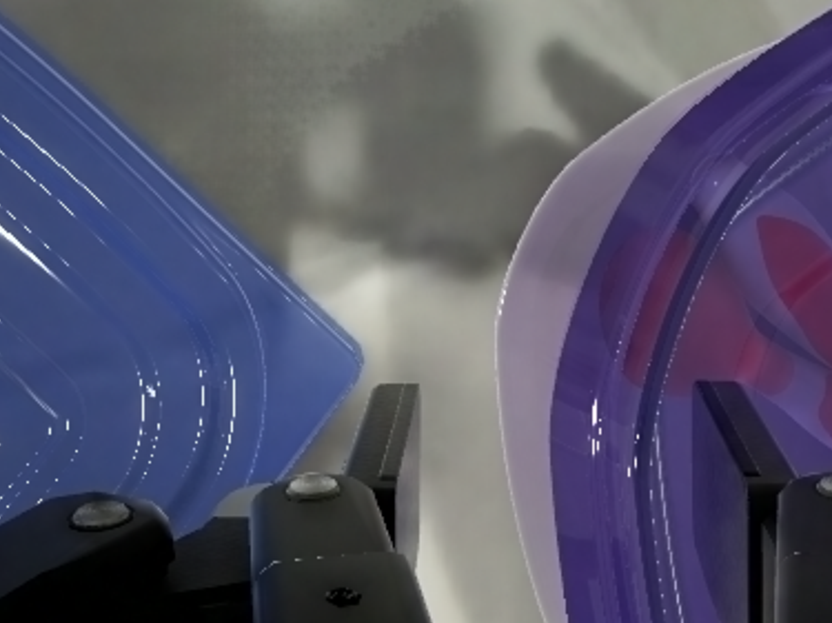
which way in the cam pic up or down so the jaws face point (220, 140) That's a move up.
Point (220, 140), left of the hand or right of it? Left, judging by the image.
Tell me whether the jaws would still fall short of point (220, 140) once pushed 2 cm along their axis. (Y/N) Y
